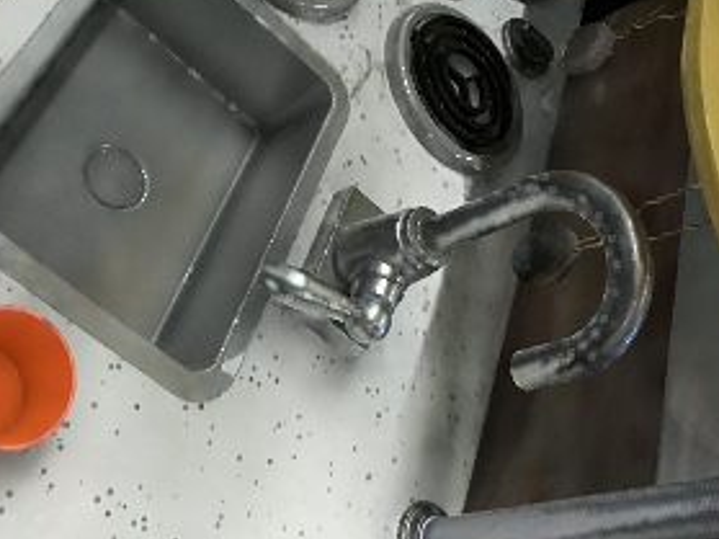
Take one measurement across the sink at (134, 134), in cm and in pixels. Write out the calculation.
True span ≈ 18.5 cm
Edges: (20, 51), (291, 248)
Span in the image = √((291 - 20)² + (248 - 51)²) = 335 px
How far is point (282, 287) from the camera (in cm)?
49.9
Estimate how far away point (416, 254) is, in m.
0.503
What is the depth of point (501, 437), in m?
0.579
